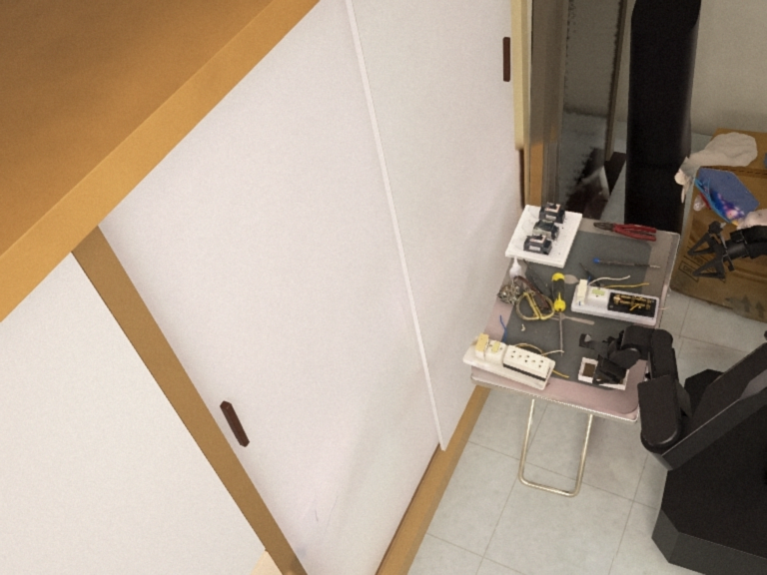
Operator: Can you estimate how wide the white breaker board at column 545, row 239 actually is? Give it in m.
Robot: 0.19 m.
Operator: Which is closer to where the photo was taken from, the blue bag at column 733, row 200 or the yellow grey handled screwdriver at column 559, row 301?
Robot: The yellow grey handled screwdriver.
